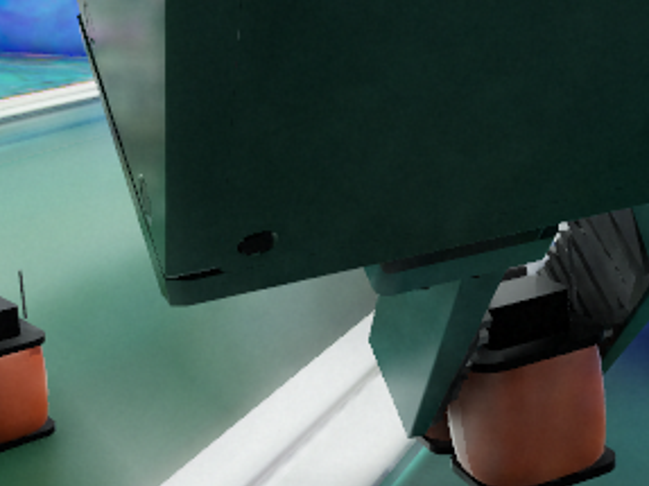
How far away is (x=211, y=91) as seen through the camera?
0.308 ft

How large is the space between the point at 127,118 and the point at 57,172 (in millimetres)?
532

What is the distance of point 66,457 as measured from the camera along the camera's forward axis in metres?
0.294

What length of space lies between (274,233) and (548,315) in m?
0.100

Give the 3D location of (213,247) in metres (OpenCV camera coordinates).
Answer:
(-0.012, 0.001, 0.114)

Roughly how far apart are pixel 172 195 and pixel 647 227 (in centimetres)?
11.3

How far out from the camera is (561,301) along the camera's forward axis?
20.3 cm

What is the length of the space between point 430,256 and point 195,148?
0.157 feet

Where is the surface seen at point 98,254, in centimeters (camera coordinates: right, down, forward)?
(-9.9, 0.5, 47.6)

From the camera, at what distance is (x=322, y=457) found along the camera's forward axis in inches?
10.83

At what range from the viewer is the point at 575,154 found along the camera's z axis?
0.404 feet

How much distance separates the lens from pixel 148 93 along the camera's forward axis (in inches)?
3.98

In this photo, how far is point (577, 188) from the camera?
130mm

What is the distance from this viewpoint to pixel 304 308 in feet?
1.328

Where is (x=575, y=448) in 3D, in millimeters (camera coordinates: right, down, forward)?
(49, 40, 202)

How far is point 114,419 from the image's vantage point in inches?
12.44
